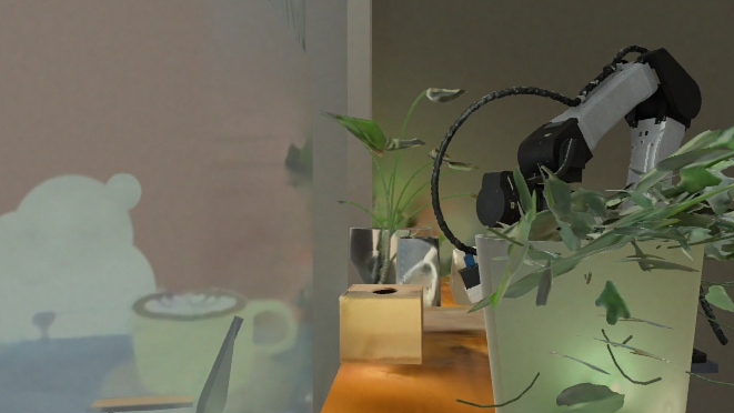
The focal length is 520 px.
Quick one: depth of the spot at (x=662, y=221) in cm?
Its depth is about 22.3 centimetres.
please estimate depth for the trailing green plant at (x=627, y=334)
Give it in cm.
Somewhere near 30.3 centimetres.
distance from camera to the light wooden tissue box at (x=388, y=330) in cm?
That's 70.8 centimetres.
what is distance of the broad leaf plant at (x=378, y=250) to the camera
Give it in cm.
The camera is 126.5 centimetres from the broad leaf plant at (x=378, y=250).
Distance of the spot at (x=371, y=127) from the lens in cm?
I'd estimate 127.7 centimetres.
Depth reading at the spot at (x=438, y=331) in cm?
84.0 centimetres or so.
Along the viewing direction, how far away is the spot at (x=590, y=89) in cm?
71.9 centimetres.
